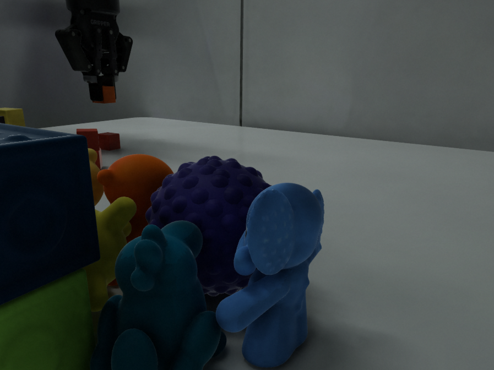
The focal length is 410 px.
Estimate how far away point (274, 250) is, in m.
0.162
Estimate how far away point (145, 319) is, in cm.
16.8
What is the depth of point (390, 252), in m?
0.333
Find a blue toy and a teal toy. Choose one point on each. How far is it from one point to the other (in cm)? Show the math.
Blue toy: pixel (278, 217), depth ≈ 16.1 cm
Teal toy: pixel (147, 358), depth ≈ 15.9 cm
Offset in the image plane ≈ 7.5 cm
Depth offset = 16.1 − 15.9 = 0.2 cm
Straight-line distance = √(offset in the image plane² + depth offset²) = √(7.5² + 0.2²) = 7.5 cm
